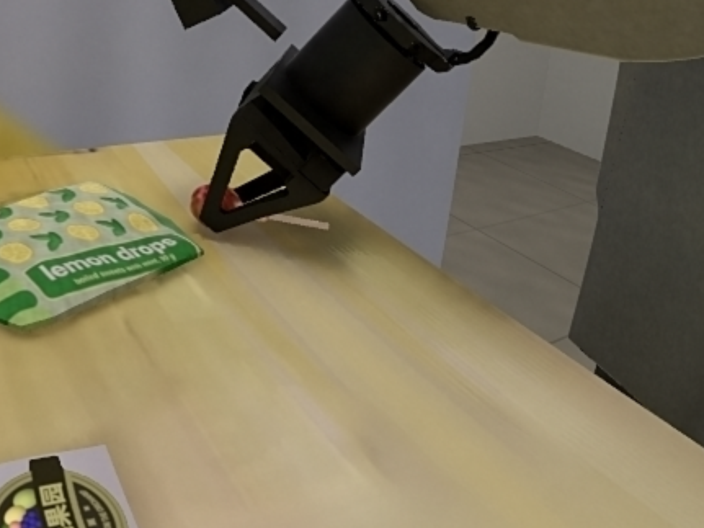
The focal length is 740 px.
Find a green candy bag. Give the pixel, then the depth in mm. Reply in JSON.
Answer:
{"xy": [15, 262], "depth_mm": 360}

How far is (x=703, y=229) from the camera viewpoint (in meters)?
0.448

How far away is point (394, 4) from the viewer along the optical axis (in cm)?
39.6

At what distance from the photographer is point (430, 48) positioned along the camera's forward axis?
0.370 meters

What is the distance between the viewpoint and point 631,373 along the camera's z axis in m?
0.524

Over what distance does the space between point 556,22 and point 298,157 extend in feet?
0.502

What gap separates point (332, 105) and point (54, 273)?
0.168 metres

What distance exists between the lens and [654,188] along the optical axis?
0.486 m

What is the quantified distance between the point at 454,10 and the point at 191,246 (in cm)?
19.4

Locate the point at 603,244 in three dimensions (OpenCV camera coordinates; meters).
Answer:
(0.190, -0.011, 0.542)

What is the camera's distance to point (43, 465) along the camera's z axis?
0.764ft

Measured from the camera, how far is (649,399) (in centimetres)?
50.8

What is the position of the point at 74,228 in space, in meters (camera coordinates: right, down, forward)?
(-0.157, -0.018, 0.400)

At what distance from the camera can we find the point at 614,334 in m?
0.538
